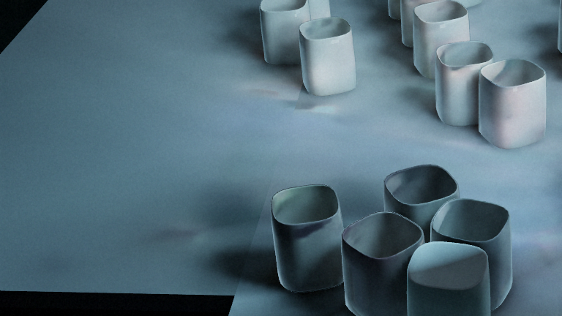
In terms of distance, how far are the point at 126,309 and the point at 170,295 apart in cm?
5.8

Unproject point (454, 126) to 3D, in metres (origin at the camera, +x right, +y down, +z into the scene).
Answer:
(0.228, -0.042, 1.359)

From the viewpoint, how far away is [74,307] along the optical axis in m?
1.16

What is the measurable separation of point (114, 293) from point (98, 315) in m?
0.04

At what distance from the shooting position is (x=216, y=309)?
1125mm

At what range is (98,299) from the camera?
1.15 m

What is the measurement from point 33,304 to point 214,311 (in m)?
0.21

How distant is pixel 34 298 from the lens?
3.811ft

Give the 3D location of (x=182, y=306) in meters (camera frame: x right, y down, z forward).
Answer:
(-0.107, 0.163, 1.131)

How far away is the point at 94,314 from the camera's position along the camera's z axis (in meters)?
1.16

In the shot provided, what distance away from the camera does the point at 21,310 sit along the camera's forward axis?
117.9cm

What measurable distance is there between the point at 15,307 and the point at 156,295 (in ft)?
0.57

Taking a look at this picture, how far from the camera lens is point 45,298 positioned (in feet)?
3.80

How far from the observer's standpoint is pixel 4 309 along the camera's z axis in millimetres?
1183

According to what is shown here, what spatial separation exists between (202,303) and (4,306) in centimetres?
23.5

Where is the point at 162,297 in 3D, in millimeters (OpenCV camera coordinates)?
(-129, 152, 1129)

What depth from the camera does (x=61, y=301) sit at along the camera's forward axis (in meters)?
1.16

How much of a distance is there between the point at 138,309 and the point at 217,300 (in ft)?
0.31
